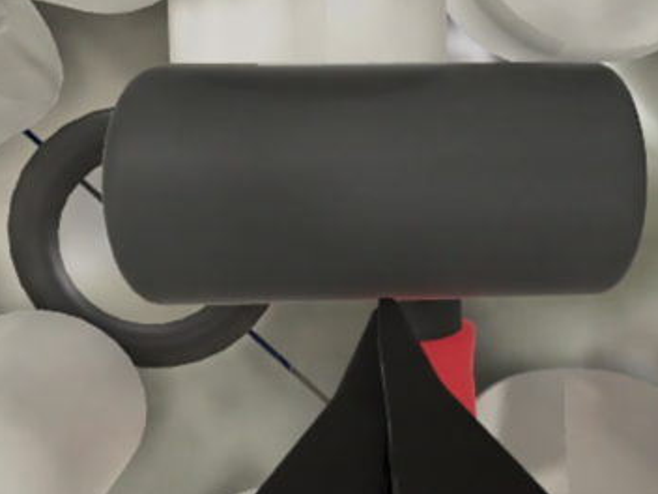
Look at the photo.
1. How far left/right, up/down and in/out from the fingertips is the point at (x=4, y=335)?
9.6 cm to the left, 2.5 cm down and 2.8 cm forward, gripper frame.
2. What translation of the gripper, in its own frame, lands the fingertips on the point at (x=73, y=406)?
That's 7.4 cm to the left, 3.4 cm down and 1.2 cm forward.
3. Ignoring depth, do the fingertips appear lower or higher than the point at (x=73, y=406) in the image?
In the image, the fingertips appear higher than the point at (x=73, y=406).
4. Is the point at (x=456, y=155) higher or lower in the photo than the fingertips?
The point at (x=456, y=155) is higher in the photo.
